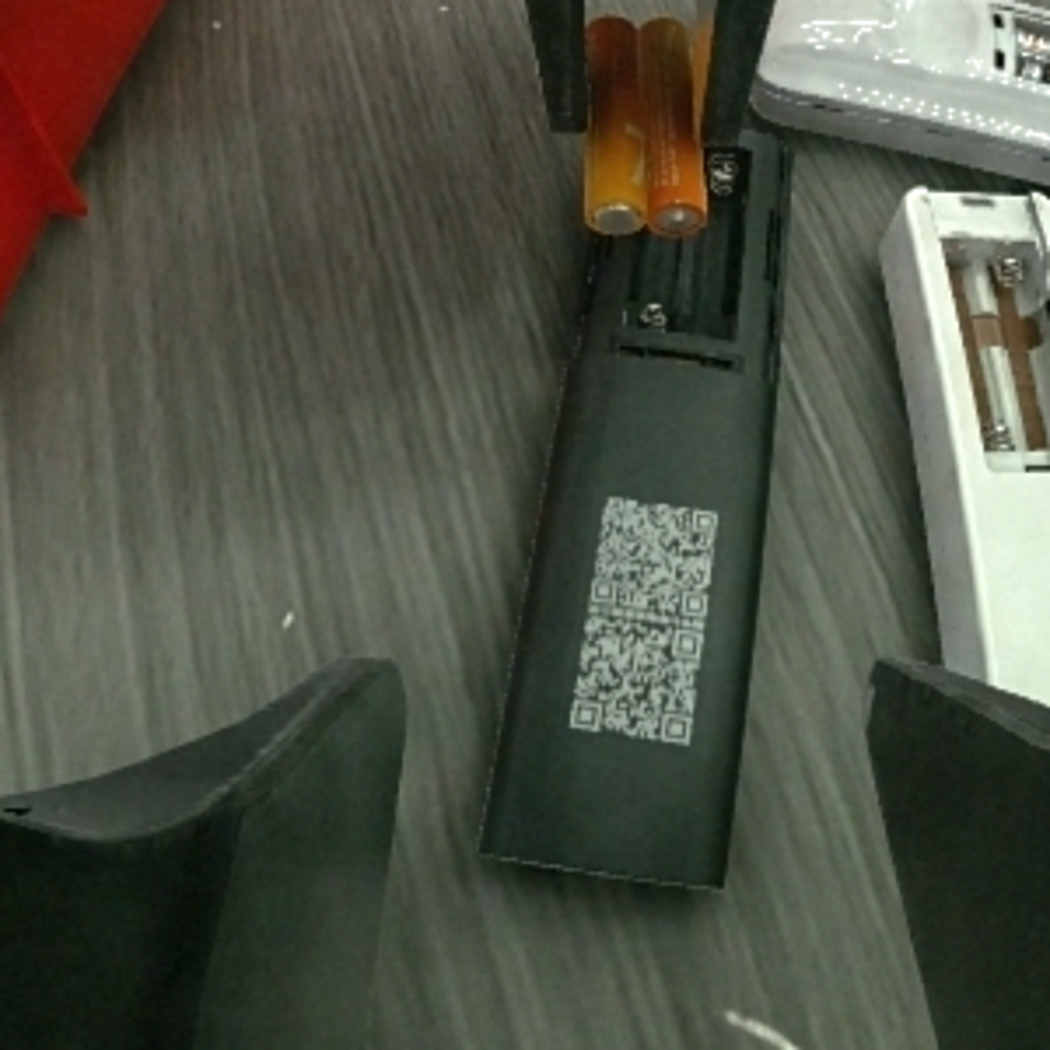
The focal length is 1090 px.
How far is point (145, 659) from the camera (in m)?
0.185
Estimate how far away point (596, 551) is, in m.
0.180
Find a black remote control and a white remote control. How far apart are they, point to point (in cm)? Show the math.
Black remote control: pixel (628, 477), depth ≈ 18.6 cm
White remote control: pixel (862, 22), depth ≈ 22.8 cm
Offset across the image ≈ 11.2 cm
Depth offset = 22.8 - 18.6 = 4.2 cm
Distance = sqrt(offset across the image^2 + depth offset^2) = sqrt(11.2^2 + 4.2^2) = 12.0 cm
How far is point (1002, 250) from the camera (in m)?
0.207
